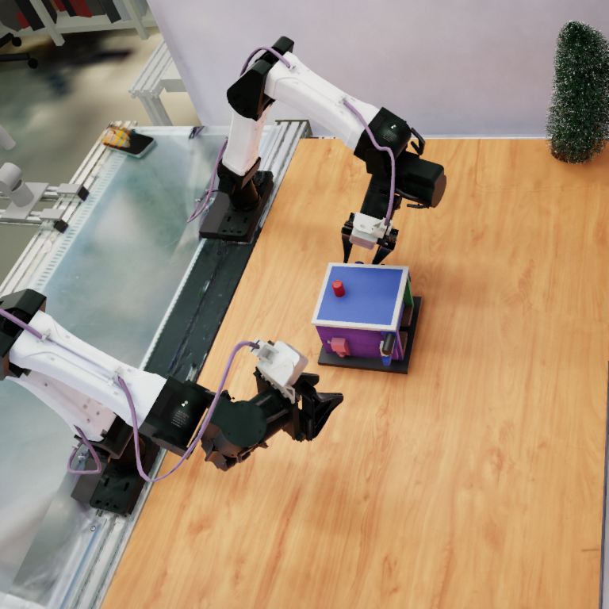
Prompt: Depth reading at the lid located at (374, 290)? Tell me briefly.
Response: Around 1104 millimetres.

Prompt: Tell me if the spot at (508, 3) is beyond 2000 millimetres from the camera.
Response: No

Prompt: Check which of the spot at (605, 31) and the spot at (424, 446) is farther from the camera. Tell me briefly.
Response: The spot at (605, 31), I'd say.

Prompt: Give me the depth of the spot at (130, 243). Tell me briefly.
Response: Maybe 1506 millimetres.

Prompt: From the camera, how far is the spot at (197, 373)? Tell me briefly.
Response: It's about 1242 millimetres away.

